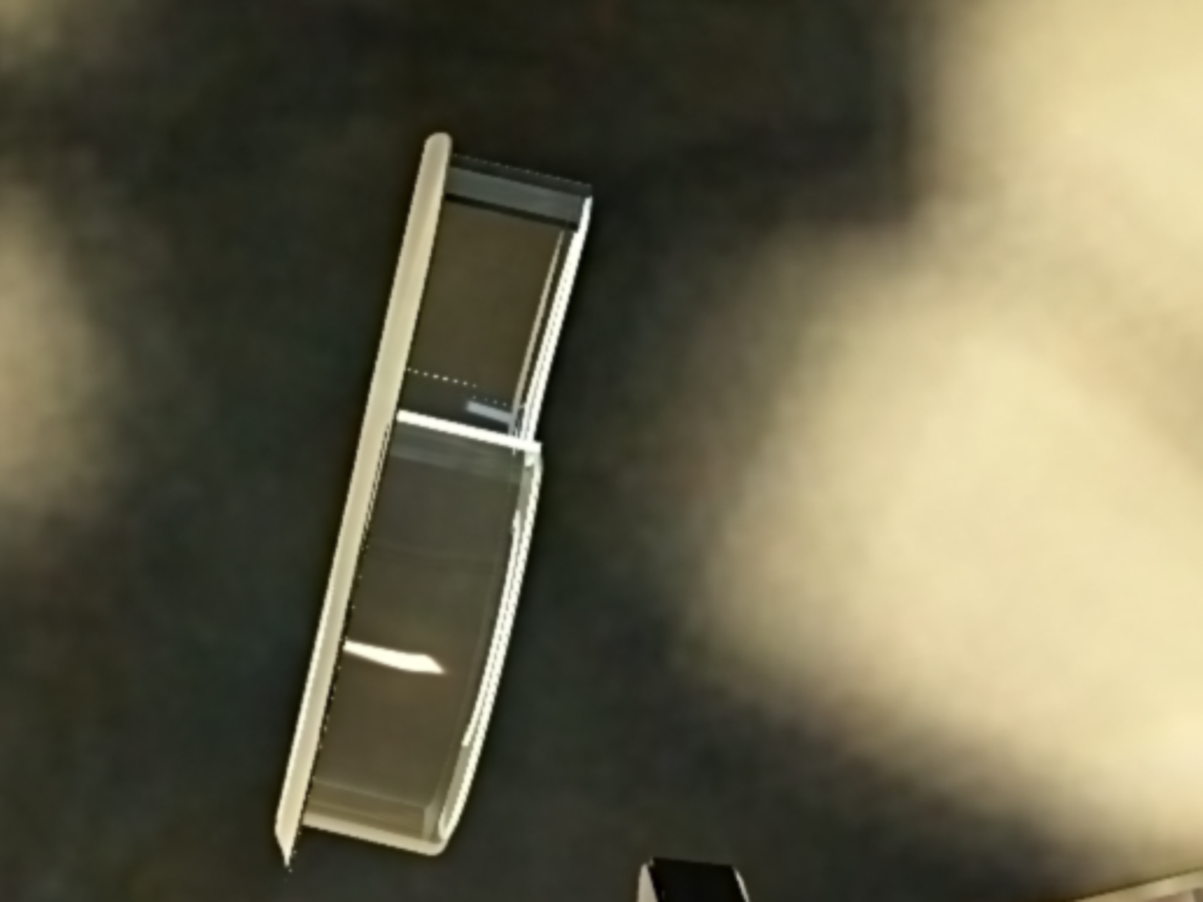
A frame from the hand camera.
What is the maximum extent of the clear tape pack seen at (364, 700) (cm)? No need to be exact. 9 centimeters
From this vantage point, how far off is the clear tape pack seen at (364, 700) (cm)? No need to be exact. 32 centimeters
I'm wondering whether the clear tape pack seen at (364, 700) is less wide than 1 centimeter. No
